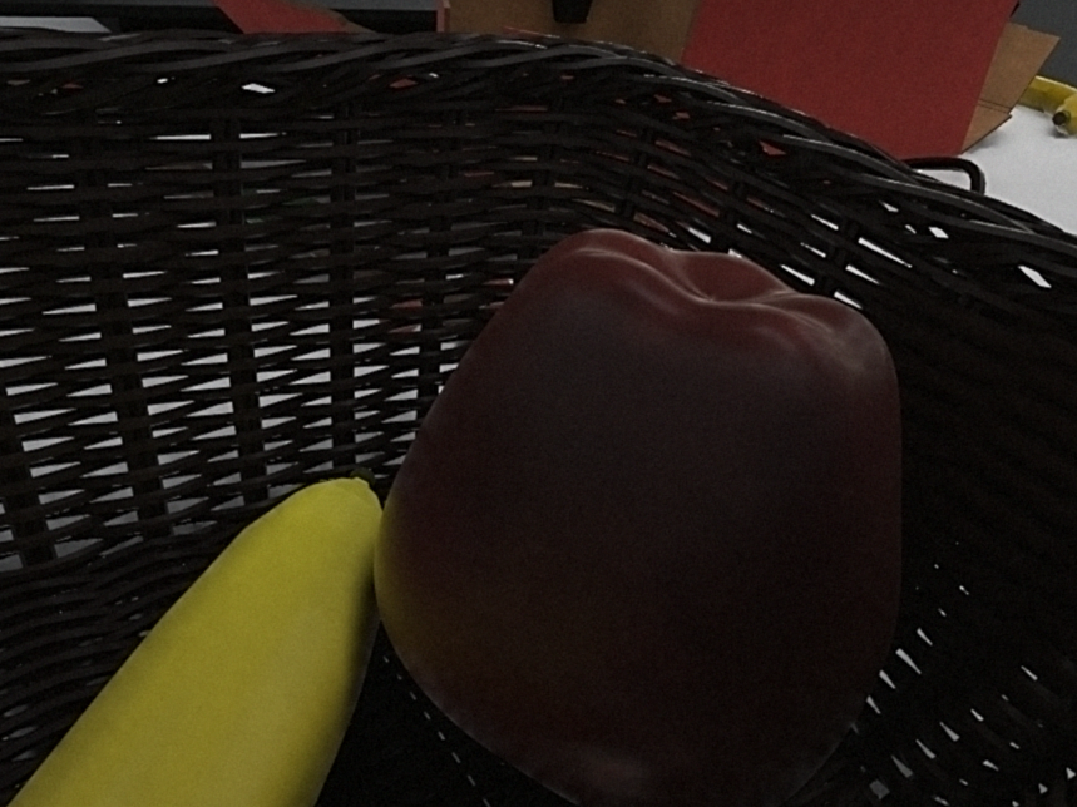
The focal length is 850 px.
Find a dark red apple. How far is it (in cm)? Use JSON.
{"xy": [630, 494], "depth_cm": 9.7}
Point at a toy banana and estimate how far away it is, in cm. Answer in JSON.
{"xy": [1066, 115], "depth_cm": 67.6}
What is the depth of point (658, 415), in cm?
9.6
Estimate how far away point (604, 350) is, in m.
0.10
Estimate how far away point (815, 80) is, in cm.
40.4
